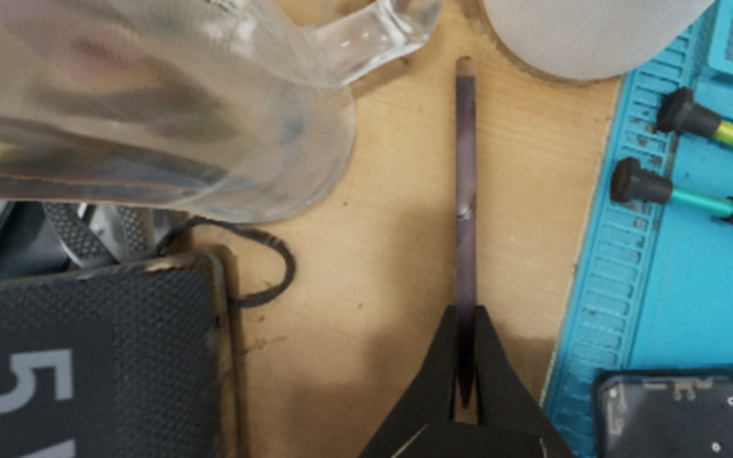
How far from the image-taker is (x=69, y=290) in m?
0.136

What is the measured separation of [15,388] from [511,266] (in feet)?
0.480

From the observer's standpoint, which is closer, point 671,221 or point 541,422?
point 541,422

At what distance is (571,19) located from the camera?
9.2 cm

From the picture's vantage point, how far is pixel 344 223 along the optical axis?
0.162 meters

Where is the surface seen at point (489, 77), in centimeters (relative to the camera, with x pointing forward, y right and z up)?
(14.6, 5.2, 6.3)

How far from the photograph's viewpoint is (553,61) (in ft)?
0.396

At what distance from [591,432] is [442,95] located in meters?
0.138

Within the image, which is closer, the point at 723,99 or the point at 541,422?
the point at 541,422

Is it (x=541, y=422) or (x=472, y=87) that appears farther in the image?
(x=472, y=87)

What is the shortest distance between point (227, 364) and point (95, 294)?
0.046 meters

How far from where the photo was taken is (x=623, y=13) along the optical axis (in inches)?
3.19

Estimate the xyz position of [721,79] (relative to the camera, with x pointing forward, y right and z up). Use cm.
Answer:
(11.6, 13.8, 5.7)

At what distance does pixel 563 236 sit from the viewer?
0.141 m

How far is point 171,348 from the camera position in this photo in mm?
139

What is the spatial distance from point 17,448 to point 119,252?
0.204 feet

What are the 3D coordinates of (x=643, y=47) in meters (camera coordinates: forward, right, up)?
(0.100, 0.089, 0.058)

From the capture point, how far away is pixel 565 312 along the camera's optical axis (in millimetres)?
139

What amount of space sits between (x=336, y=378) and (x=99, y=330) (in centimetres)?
7.3

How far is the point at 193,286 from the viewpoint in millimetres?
145

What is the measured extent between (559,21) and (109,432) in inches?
6.56
